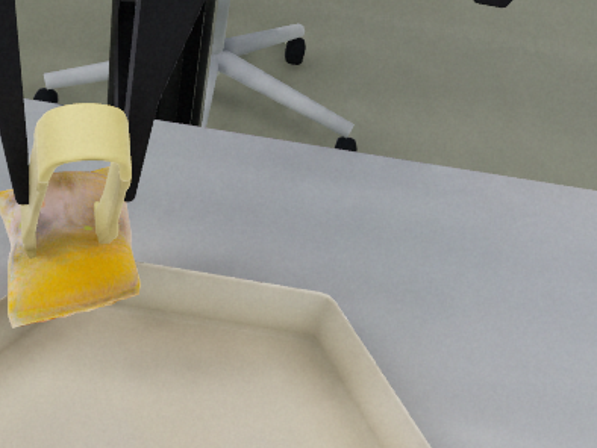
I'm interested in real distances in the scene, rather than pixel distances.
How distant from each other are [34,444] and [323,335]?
0.431 ft

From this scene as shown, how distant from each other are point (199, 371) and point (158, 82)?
0.177 meters

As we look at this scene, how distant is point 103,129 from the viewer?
0.214 meters

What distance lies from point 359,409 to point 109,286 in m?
0.124

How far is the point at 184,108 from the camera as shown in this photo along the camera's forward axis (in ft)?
3.161

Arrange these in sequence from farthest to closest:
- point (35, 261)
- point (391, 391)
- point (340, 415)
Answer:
point (340, 415) → point (391, 391) → point (35, 261)

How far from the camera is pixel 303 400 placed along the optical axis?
39.4 cm

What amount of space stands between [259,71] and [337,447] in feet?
4.519

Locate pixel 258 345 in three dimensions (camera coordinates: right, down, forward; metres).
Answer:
(-0.018, 0.055, 0.411)

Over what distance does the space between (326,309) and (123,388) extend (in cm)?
9.3

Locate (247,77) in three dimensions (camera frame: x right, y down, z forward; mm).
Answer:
(-95, -274, 1695)

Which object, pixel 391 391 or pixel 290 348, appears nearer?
pixel 391 391

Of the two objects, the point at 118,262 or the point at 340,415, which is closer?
the point at 118,262

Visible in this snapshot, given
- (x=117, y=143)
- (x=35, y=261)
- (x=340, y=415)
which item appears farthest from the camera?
(x=340, y=415)

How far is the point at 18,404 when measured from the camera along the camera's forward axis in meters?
0.368

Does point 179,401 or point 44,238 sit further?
point 179,401

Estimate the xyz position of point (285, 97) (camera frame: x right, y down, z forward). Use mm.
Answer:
(-24, -237, 1696)

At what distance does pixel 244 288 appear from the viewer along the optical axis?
0.400 metres

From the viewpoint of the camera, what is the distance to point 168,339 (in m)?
0.405

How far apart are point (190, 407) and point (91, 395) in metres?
0.041

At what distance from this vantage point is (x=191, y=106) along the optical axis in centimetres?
96.2

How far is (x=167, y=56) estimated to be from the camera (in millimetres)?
248

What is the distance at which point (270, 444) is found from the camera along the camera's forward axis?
37.5 cm
